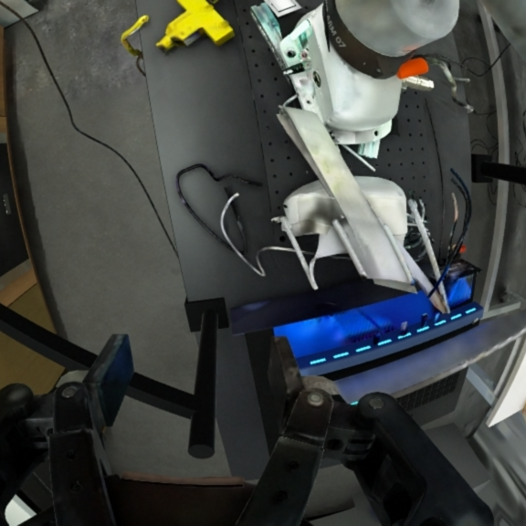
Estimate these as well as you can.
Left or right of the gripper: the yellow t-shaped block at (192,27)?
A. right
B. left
B
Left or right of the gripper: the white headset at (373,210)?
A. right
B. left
A
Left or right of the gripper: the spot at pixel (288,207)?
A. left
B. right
B
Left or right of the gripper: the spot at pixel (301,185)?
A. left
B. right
B
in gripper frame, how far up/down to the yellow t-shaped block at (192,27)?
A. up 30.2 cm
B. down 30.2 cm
A
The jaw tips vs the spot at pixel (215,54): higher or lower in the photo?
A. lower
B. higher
A
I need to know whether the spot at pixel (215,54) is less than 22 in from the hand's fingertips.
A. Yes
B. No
A
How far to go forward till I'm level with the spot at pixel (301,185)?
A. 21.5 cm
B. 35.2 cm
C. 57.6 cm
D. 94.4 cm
B
